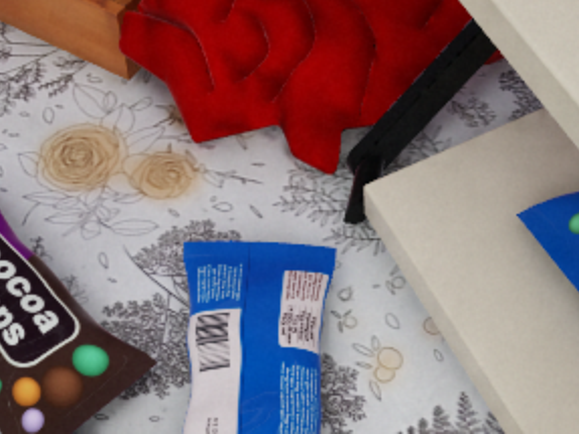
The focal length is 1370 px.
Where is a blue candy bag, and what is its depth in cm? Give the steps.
Pixel: (253, 376)
Endpoints: (188, 336), (320, 338)
Size in pixels = √((320 - 188)² + (338 - 336)²) = 132 px
True size ≈ 5.5 cm
Depth = focal length × true size / size in pixels = 1370 × 5.5 / 132 = 57.1 cm
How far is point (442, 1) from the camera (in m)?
0.666
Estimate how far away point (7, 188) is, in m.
0.633
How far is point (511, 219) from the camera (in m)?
0.602
